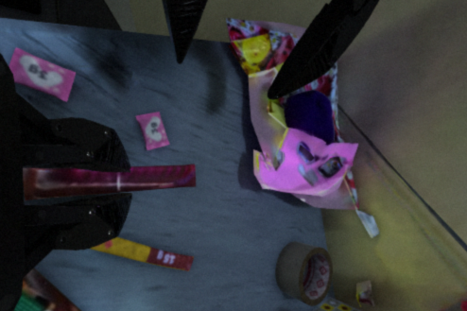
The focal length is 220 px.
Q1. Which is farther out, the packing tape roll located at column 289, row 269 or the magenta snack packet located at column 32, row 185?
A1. The packing tape roll lies farther out.

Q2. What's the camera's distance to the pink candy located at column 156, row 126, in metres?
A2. The depth is 0.251 metres.

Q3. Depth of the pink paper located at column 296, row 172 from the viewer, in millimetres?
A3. Approximately 327 millimetres.

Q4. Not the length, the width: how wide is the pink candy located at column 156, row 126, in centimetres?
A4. It measures about 2.7 centimetres.

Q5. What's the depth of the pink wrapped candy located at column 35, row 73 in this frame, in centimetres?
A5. Maybe 19.4 centimetres.

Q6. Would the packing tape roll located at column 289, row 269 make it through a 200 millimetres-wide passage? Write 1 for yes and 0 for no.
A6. 1

